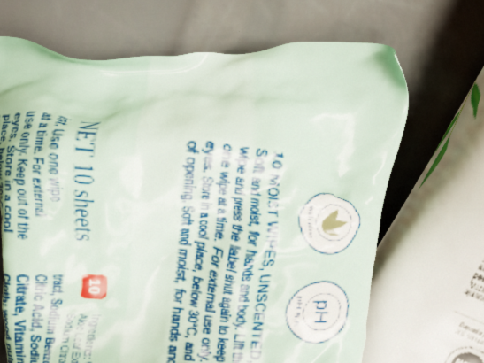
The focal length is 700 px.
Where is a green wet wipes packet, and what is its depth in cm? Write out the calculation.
Position in the image: (249, 257)
Edges: (1, 308), (368, 311)
Size in pixels = √((368 − 1)² + (311 − 308)²) = 367 px
Real size ≈ 6.9 cm
Depth = focal length × real size ÷ size in pixels = 700 × 6.9 ÷ 367 = 13.2 cm
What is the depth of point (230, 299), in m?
0.130
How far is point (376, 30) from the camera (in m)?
0.159
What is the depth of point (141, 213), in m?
0.126
